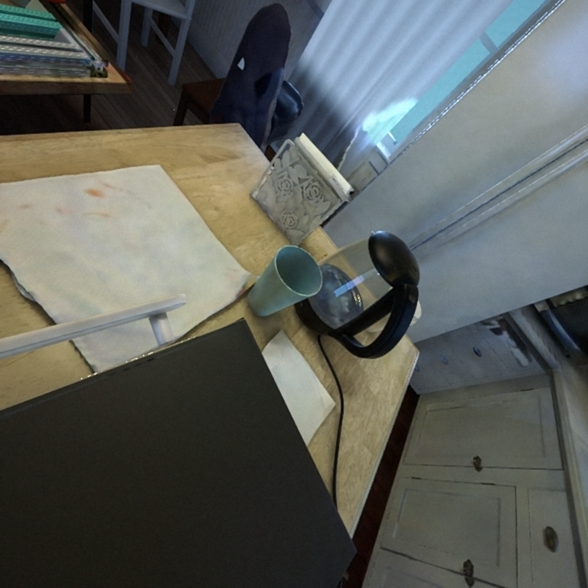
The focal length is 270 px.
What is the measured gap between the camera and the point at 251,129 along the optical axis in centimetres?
105.1

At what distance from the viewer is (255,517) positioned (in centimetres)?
18.1

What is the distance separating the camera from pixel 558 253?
112.5 cm

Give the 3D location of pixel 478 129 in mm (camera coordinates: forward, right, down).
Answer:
(1079, 734, -655)

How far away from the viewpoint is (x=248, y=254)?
0.545 meters

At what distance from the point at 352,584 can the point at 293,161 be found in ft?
5.857

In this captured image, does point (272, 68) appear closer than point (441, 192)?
Yes

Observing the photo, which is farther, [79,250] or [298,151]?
[298,151]

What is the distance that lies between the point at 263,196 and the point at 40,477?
56.1 cm

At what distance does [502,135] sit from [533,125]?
0.089 metres

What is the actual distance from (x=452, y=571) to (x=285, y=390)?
4.045 ft

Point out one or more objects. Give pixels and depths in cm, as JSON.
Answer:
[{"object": "napkin holder", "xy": [324, 206], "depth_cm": 54.4}, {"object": "glass electric kettle", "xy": [378, 280], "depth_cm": 42.2}, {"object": "teal cup", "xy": [269, 291], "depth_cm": 42.2}, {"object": "chair", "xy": [248, 83], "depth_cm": 95.8}]

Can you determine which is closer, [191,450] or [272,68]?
[191,450]

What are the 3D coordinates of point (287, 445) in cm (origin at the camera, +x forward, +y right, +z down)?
(21.4, -0.5, 11.9)

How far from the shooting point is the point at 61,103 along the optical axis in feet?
4.760

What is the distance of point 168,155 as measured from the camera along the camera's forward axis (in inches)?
21.13

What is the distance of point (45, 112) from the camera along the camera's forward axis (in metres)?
1.382

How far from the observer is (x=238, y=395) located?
0.208m
